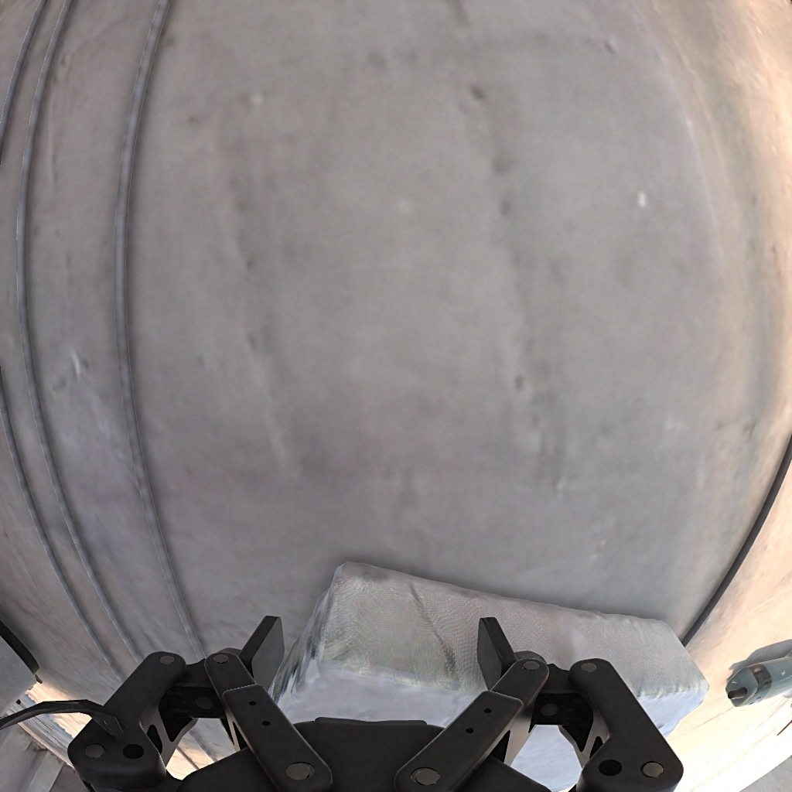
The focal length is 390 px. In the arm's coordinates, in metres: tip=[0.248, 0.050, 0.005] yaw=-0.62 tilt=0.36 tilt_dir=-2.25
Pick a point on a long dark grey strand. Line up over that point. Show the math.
Long dark grey strand: pixel (746, 544)
Going straight down, the gripper lands at: (384, 568)
Offset right in the picture ≈ 0.257 m
Offset up in the picture ≈ -0.014 m (measured in the arm's xy plane; from this camera angle, the point appears above the landing spot)
Picture right, in the arm's axes = (cos(yaw), sin(yaw)) = (cos(-0.62), sin(-0.62)) = (0.814, -0.581)
Picture up, in the arm's axes = (-sin(yaw), cos(yaw)) = (0.581, 0.814)
Move = offset right * picture right + offset up * picture up = 0.257 * (0.814, -0.581) + (-0.014) * (0.581, 0.814) = (0.201, -0.161) m
Target = tip + move = (0.248, 0.050) + (0.201, -0.161) = (0.449, -0.111) m
Distance to move = sqrt(0.201^2 + (-0.161)^2) = 0.258 m
Lined up before moving (within 0.02 m)? 0.258 >= 0.02, so no
